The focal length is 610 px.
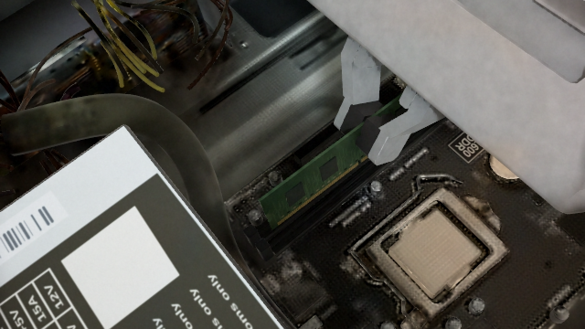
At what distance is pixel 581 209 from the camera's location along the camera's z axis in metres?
0.20

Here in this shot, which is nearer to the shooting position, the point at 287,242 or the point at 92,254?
the point at 92,254

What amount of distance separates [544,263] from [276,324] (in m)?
0.19

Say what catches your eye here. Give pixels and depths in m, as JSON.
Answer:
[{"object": "green ram module", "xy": [332, 168], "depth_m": 0.288}]

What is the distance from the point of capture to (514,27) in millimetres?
211

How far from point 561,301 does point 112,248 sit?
217 mm

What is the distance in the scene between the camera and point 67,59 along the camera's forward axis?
0.34 metres

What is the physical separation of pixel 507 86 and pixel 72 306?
157 millimetres

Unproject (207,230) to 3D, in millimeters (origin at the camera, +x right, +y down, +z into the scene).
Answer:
(-22, 17, 158)

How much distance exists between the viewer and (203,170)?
30.2cm

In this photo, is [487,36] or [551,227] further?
[551,227]

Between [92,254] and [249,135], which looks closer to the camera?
[92,254]

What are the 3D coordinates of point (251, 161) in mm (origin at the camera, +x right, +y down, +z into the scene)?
(-23, -2, 348)

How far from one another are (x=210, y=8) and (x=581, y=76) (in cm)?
22.9

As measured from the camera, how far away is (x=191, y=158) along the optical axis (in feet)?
0.98

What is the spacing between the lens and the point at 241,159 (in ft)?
1.15

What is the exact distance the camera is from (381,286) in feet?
0.98

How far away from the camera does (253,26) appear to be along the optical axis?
1.341 feet
